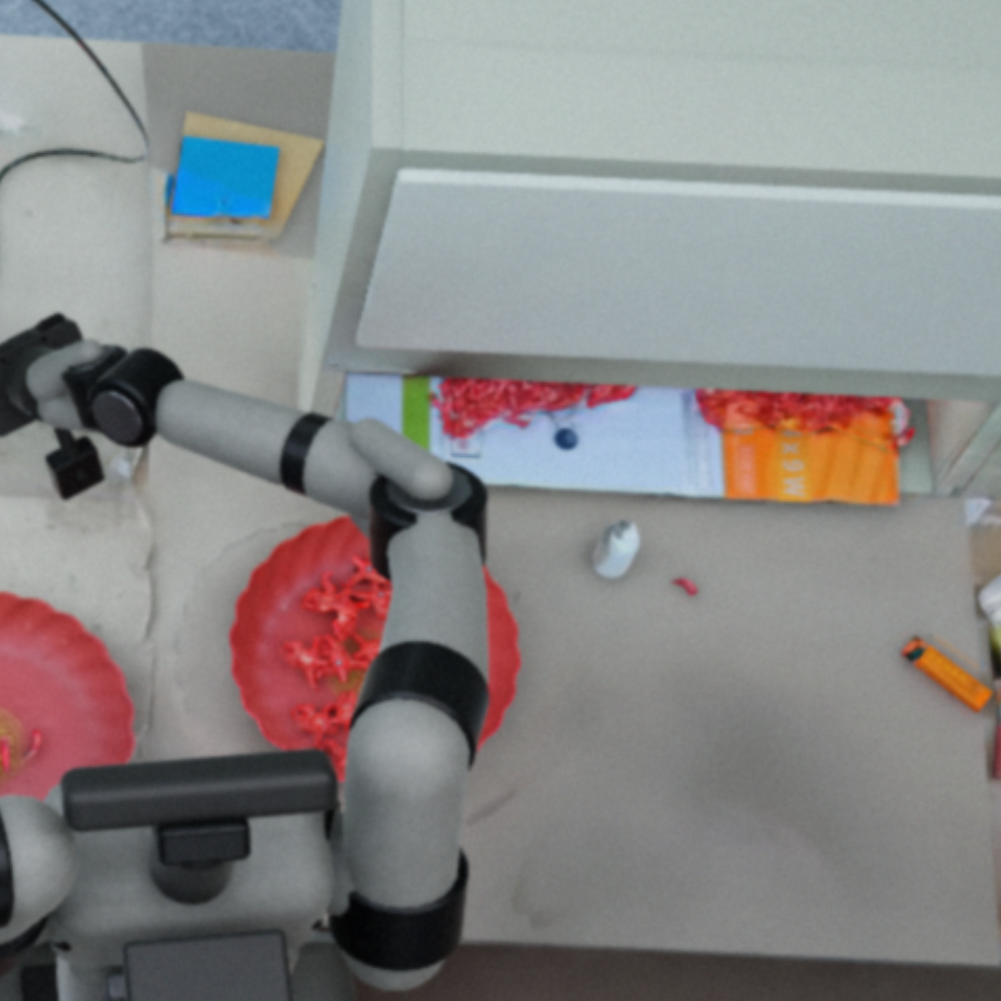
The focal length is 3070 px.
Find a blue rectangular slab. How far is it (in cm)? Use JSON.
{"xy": [216, 168], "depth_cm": 285.4}
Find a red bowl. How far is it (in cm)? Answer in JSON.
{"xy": [268, 673], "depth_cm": 266.7}
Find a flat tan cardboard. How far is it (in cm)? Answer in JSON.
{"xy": [304, 157], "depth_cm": 287.0}
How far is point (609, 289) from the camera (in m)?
2.376
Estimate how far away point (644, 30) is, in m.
2.248
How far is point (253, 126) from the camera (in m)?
2.881
